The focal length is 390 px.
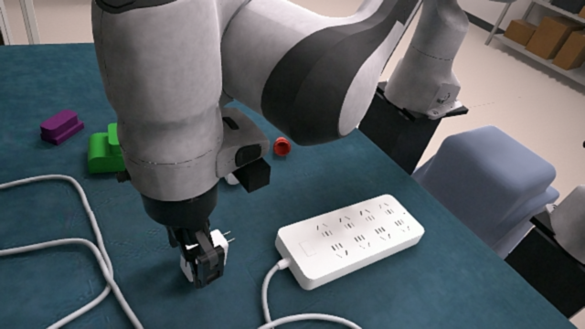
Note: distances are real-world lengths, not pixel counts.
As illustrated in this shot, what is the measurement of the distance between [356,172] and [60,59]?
66.3cm

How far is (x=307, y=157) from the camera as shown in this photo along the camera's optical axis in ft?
2.436

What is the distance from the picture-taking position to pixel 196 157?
12.34 inches

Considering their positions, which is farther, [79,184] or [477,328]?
[79,184]

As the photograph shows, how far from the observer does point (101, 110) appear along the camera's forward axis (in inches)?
28.43

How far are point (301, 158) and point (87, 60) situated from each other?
52.1cm

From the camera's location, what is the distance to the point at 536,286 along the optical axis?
740 millimetres

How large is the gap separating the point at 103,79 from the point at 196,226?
6.66 inches

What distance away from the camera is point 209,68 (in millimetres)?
275

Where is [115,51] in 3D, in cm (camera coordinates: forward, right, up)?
(24.5, -11.2, 7.1)

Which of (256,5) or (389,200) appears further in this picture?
(389,200)

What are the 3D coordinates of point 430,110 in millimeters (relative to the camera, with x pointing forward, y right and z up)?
(970, 344, 136)

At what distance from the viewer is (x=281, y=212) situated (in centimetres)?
61.8

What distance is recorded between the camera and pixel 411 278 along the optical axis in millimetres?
571

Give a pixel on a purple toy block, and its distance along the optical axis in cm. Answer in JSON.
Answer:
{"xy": [58, 135], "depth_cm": 62.4}

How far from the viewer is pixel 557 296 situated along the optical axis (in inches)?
27.92

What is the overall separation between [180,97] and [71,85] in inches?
24.33

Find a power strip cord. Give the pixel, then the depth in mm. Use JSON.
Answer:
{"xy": [88, 306], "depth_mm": 436}

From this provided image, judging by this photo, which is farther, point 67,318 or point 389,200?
point 389,200

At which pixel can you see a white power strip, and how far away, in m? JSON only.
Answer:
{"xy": [360, 234], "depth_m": 0.577}
